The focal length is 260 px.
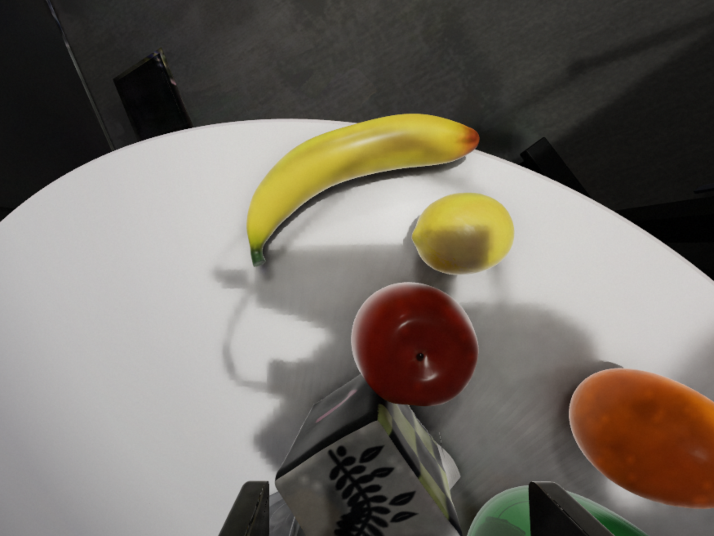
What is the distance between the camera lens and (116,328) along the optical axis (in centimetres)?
23.5

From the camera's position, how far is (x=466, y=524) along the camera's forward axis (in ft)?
0.740

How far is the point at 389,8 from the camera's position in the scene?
88.4 cm

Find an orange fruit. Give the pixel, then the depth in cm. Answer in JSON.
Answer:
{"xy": [689, 468], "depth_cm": 14.0}

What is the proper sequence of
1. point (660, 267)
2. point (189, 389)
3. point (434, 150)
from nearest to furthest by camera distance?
point (434, 150), point (660, 267), point (189, 389)

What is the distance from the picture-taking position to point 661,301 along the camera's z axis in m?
0.201

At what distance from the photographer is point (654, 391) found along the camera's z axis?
0.522 feet

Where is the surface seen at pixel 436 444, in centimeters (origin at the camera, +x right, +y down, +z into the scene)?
(5.8, 13.7, 20.8)

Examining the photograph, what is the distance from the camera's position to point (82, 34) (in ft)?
3.137

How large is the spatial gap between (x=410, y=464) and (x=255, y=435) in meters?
0.160

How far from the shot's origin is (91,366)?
24.1cm

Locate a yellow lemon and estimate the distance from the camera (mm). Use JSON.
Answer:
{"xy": [477, 221], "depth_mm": 153}

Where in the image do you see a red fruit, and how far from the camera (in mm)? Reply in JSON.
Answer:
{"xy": [429, 359], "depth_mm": 145}

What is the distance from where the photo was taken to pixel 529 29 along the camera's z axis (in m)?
0.866

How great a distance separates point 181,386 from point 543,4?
4.355 ft

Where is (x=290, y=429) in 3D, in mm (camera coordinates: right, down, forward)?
(-62, 145, 230)

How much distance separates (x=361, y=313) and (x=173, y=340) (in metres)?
0.191

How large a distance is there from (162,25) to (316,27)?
0.598 m

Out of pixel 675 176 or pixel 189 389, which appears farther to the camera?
pixel 675 176

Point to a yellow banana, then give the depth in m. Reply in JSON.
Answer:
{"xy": [391, 137], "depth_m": 0.168}

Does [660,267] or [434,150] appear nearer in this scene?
[434,150]
